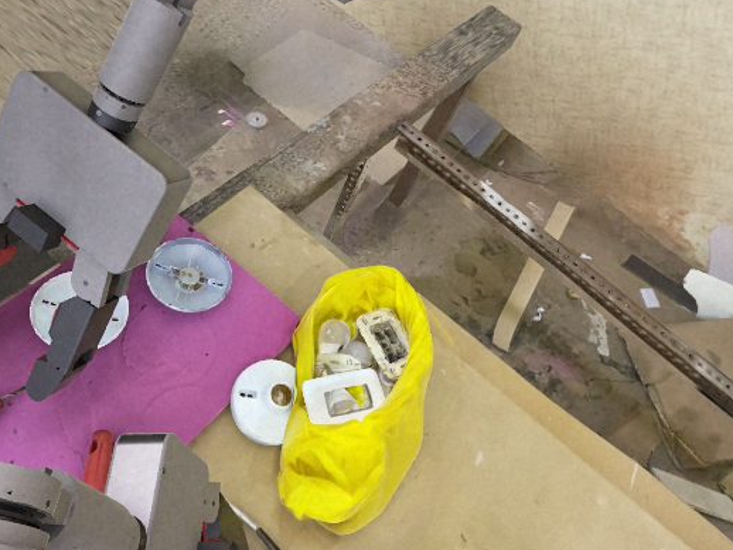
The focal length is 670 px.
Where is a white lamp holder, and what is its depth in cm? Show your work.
Pixel: (270, 423)
Endpoints: (251, 439), (272, 359)
Size in pixels = sqrt((272 - 251)^2 + (439 - 359)^2) = 83 px
True size ≈ 10.9 cm
Distance = focal length * true size / size in pixels = 670 * 10.9 / 83 = 88.0 cm
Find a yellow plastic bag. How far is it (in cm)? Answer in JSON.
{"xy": [330, 463], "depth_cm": 75.5}
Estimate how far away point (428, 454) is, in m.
0.93
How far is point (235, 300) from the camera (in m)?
0.96
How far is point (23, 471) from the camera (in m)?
0.35
